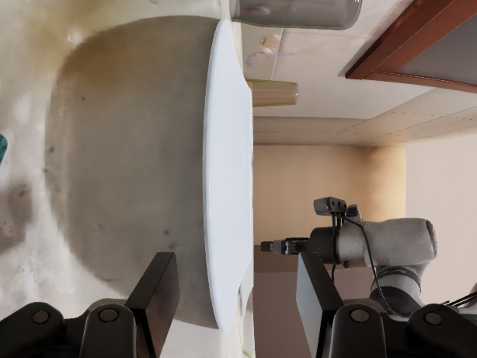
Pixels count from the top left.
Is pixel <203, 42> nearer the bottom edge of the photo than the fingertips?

no

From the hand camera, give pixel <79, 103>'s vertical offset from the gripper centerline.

up: 7.1 cm

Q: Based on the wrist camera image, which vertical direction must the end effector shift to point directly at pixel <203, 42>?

up

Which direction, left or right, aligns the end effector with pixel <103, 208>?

left

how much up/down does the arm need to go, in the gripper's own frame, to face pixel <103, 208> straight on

up: 0.5 cm

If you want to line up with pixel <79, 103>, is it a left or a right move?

left

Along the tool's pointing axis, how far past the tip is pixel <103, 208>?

6.4 cm

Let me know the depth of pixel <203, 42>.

20.1 cm

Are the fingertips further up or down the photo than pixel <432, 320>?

up

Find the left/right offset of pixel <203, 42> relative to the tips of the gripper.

left: 2.8 cm

